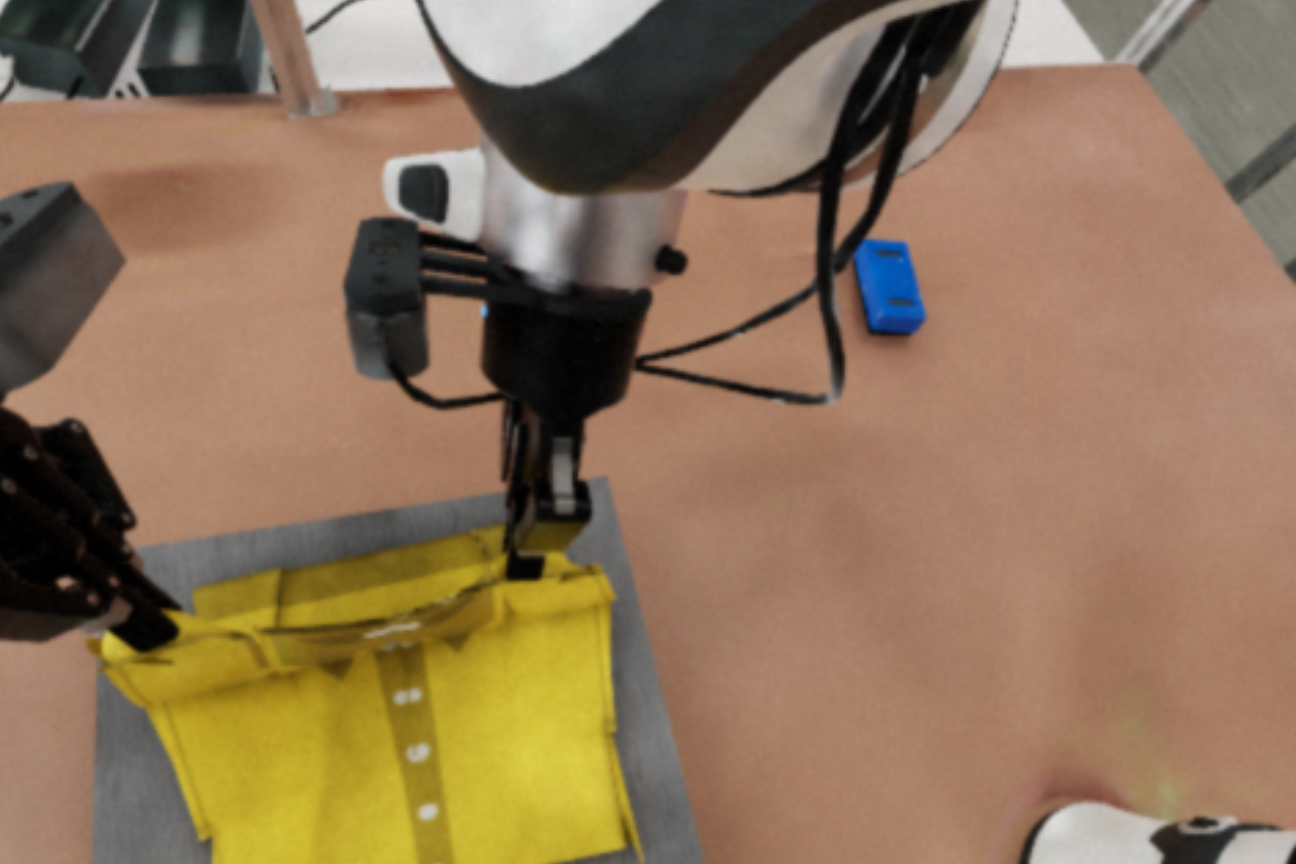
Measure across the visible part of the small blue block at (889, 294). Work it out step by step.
Physical size ~ 11.4 cm
Edge pixels: (878, 240), (899, 335)
Apparent size = sqrt((899 - 878)**2 + (335 - 240)**2) = 97 px
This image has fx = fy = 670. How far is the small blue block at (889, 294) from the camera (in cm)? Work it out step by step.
Depth = focal length * physical size / apparent size = 670 * 11.4 / 97 = 78.7 cm
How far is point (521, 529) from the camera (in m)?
0.338
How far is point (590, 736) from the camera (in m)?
0.451
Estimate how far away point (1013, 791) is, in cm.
58.8
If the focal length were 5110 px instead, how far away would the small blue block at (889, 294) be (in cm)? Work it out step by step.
Depth = focal length * physical size / apparent size = 5110 * 11.4 / 97 = 600.6 cm
